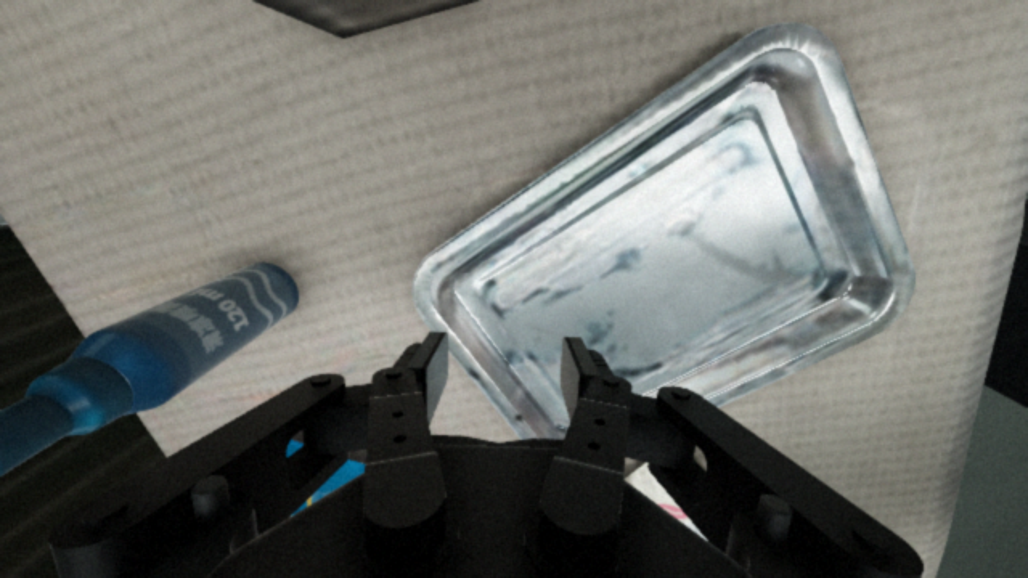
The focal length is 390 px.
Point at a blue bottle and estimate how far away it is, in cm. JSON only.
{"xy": [222, 309], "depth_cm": 19.8}
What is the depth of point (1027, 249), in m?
0.326
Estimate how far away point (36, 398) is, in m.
0.134
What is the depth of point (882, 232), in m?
0.208
